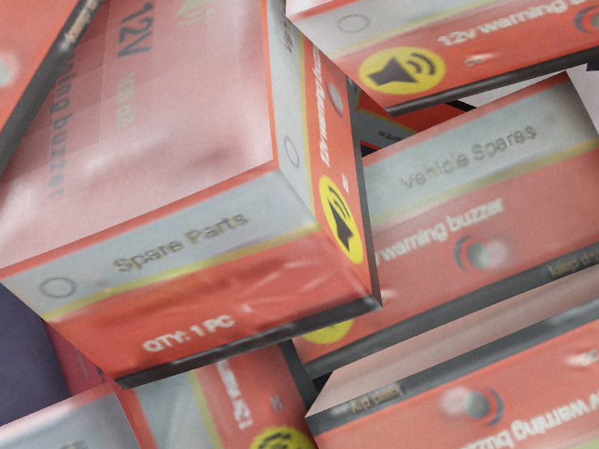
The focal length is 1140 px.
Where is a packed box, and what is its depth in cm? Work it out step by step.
Position in the image: (525, 214)
Endpoints: (405, 138), (477, 310)
Apparent span = √((477 - 405)² + (310 - 138)²) = 186 px
Actual span ≈ 4.1 cm
Depth = focal length × actual span / apparent span = 1140 × 4.1 / 186 = 25.1 cm
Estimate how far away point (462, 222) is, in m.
0.252
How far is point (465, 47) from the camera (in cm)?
20.8
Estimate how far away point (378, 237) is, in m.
0.255
